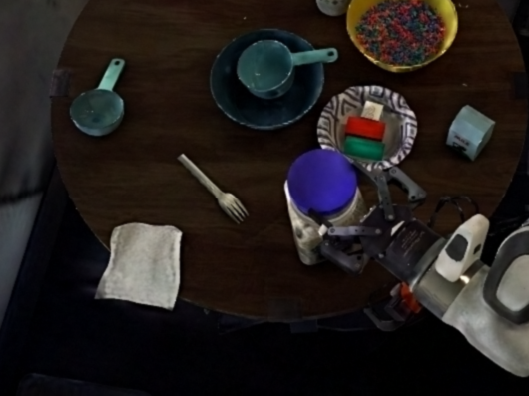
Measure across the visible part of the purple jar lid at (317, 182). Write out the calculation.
Physical size ≈ 9.1 cm
Edge pixels: (287, 182), (357, 182)
Size in pixels = 357 - 287 = 70 px
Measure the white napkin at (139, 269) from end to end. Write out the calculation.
Physical size ≈ 11.6 cm
Edge pixels: (135, 302), (147, 224)
Size in pixels = √((147 - 135)² + (302 - 224)²) = 79 px
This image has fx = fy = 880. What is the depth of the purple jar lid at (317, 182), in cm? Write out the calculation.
Distance from the camera = focal length · physical size / size in pixels = 880 · 9.1 / 70 = 114.4 cm
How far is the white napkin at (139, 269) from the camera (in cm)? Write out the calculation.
Distance from the camera = focal length · physical size / size in pixels = 880 · 11.6 / 79 = 129.2 cm
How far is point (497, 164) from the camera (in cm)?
137.3
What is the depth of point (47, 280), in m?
2.40
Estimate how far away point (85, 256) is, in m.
2.43
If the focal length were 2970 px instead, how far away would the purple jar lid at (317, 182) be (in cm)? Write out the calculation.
Distance from the camera = focal length · physical size / size in pixels = 2970 · 9.1 / 70 = 386.1 cm
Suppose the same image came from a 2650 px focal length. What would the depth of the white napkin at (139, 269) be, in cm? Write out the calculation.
Distance from the camera = focal length · physical size / size in pixels = 2650 · 11.6 / 79 = 389.1 cm
